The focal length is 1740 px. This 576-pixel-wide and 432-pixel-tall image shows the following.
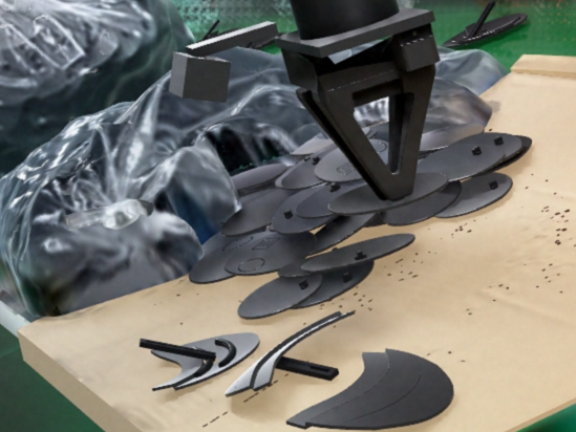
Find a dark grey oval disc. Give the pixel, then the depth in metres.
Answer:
[423, 187], 0.996 metres

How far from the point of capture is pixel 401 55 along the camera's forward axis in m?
0.93

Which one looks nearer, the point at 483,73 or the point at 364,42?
the point at 364,42

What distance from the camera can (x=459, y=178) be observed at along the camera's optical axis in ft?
3.63

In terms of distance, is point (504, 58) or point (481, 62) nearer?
point (481, 62)

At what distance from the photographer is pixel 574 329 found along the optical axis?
0.83 metres

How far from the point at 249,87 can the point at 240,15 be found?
125.5 cm

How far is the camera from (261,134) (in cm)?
124.4

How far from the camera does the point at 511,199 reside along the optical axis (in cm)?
107.5

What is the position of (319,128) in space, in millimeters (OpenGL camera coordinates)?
(23, 64, -1264)

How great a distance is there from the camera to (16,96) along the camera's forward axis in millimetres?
1656

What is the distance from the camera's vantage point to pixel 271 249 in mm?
1140

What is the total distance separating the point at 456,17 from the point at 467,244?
839 mm

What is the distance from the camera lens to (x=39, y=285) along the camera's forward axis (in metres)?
1.22

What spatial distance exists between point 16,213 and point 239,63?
20.2 centimetres

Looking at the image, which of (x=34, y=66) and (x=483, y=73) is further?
(x=34, y=66)

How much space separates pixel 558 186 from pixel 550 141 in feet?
0.31

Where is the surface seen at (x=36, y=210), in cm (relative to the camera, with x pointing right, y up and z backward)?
(-17.7, 0.4, -121.8)
